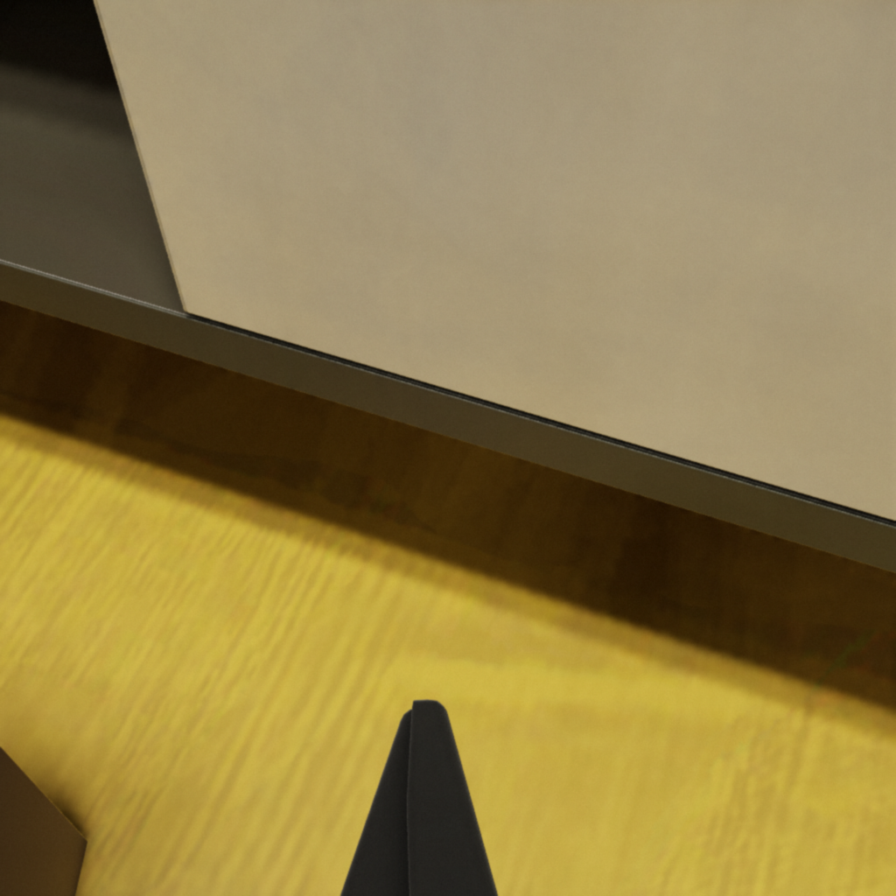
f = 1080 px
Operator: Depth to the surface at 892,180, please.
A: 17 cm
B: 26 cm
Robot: A
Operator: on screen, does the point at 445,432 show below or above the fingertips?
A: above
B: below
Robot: A
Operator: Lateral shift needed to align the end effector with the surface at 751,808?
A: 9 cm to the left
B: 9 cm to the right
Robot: B
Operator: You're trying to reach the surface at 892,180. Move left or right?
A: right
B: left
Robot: A
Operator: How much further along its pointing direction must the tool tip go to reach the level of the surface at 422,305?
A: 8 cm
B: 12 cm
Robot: B
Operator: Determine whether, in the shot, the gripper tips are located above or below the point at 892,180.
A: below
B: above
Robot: A
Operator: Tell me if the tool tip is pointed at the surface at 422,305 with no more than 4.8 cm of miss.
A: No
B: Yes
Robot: B
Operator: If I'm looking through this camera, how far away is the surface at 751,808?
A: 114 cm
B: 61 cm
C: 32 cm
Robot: C
